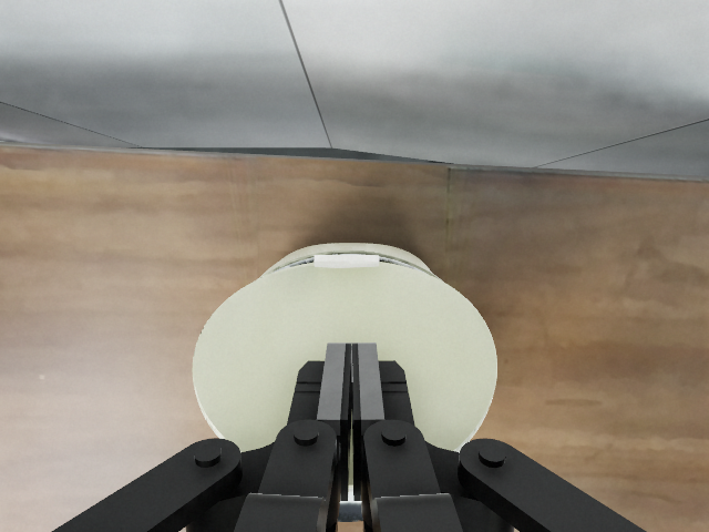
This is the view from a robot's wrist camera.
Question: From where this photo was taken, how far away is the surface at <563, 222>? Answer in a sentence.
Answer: It's about 0.382 m away.

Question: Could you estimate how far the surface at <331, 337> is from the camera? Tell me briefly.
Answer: Maybe 0.177 m.

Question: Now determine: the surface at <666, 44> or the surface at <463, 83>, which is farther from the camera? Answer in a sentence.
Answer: The surface at <463, 83> sits farther back.

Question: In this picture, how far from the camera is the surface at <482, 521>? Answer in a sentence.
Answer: It's roughly 0.098 m from the lens.

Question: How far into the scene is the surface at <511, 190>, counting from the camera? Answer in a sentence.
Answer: The depth is 0.380 m.

